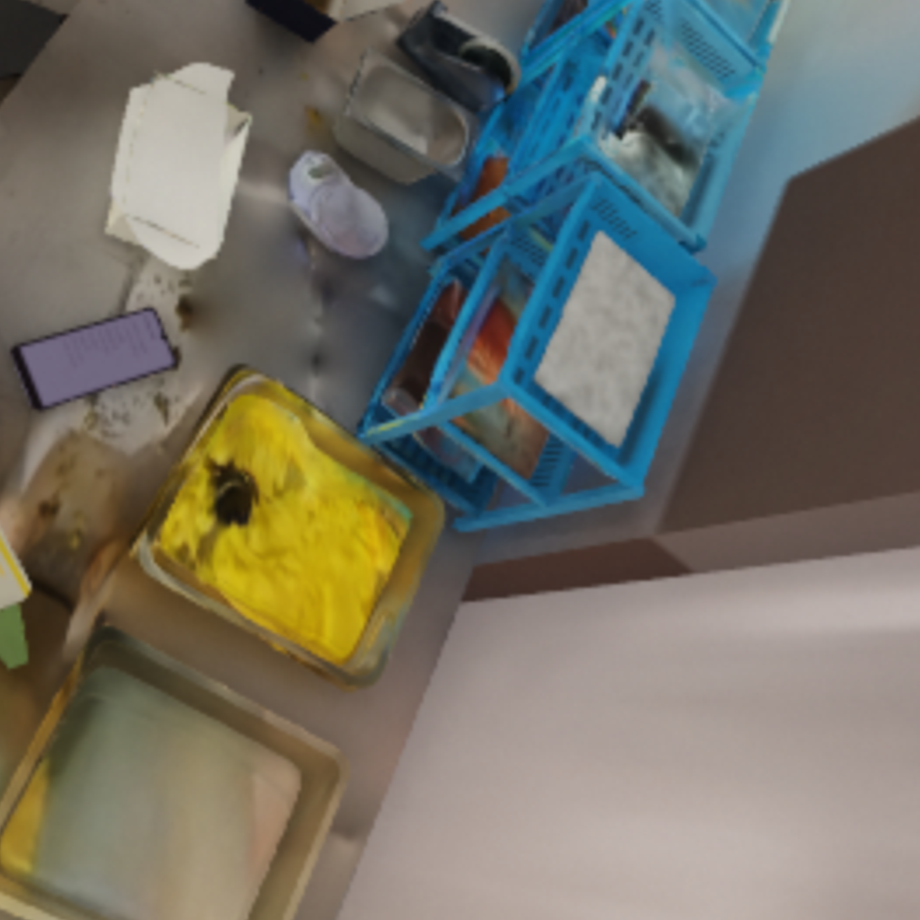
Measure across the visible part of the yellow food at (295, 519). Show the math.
Real size ≈ 19.4 cm
Opposite edges: (245, 603), (332, 459)
Size in the image = sqrt((332 - 245)^2 + (603 - 459)^2) = 168 px
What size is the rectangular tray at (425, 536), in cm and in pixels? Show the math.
Real size ≈ 30.4 cm
Opposite edges: (181, 463), (415, 588)
Size in the image = sqrt((415 - 181)^2 + (588 - 463)^2) = 265 px
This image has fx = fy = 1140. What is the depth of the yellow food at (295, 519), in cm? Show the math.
Depth = focal length * real size / size in the image = 1140 * 19.4 / 168 = 131.6 cm
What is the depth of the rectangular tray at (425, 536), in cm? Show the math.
Depth = focal length * real size / size in the image = 1140 * 30.4 / 265 = 130.8 cm
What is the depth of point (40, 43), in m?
2.13
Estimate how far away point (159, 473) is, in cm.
123.2
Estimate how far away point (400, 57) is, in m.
1.55
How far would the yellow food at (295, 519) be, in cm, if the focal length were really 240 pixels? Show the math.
Depth = focal length * real size / size in the image = 240 * 19.4 / 168 = 27.7 cm
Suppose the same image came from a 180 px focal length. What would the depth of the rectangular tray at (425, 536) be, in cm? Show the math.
Depth = focal length * real size / size in the image = 180 * 30.4 / 265 = 20.6 cm
